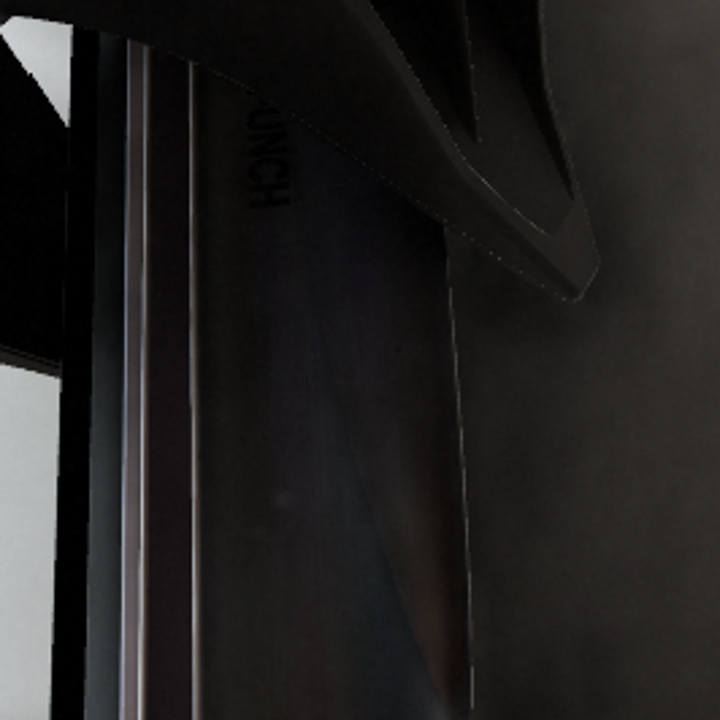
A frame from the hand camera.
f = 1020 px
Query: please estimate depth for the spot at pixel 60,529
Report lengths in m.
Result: 0.149 metres.
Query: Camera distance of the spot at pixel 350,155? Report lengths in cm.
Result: 11.0 centimetres.
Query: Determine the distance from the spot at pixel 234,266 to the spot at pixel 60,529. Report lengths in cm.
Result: 4.9 centimetres.
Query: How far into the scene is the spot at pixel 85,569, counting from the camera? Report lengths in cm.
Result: 14.8 centimetres.
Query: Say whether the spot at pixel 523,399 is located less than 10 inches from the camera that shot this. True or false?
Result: True.
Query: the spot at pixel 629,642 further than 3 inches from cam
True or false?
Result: True.
